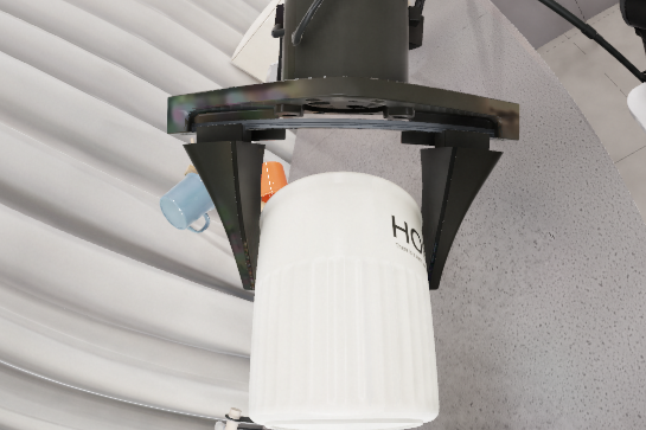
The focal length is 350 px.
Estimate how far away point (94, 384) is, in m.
0.434
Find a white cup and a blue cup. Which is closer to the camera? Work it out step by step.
White cup: at (341, 297), depth ≈ 11.6 cm
Blue cup: at (184, 210), depth ≈ 49.0 cm
Comparison: 11.6 < 49.0
Answer: white cup
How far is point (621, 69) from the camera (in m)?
1.039
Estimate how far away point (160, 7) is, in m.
0.810
